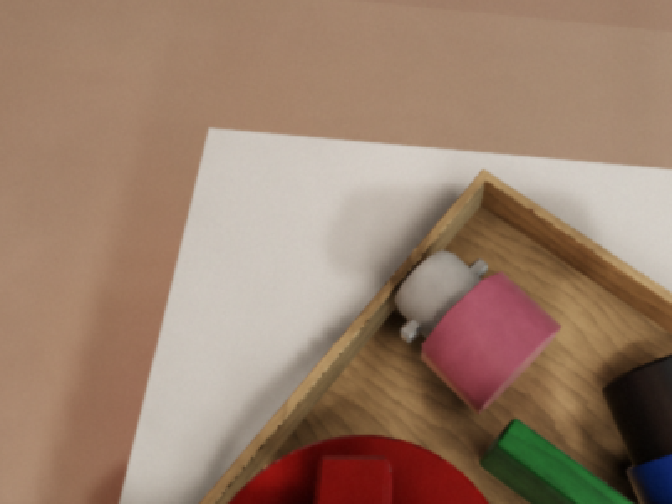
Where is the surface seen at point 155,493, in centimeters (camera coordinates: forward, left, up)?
(17.3, 4.7, -6.5)

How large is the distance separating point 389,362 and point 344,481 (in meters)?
0.079

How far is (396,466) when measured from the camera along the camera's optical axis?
0.385ft

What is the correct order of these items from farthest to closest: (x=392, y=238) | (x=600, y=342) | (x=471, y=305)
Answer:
(x=392, y=238), (x=600, y=342), (x=471, y=305)

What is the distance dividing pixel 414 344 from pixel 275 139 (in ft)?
0.279

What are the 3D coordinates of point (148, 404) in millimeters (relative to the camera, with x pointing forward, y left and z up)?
(184, 51, -43)

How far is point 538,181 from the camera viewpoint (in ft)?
0.662

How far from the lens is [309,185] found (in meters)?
0.209

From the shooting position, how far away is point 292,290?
7.65 inches

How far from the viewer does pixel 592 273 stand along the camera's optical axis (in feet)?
0.585

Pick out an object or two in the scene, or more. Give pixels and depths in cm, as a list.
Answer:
- blue eyepiece (667, 432): 13.5 cm

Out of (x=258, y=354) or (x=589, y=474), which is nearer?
(x=589, y=474)

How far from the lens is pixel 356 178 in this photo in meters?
0.209

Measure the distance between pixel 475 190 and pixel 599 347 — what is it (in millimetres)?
59

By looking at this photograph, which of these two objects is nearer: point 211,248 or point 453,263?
point 453,263

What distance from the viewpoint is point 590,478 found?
0.406 feet

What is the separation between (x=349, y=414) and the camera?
17.3 cm

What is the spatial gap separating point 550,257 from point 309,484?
0.353 feet
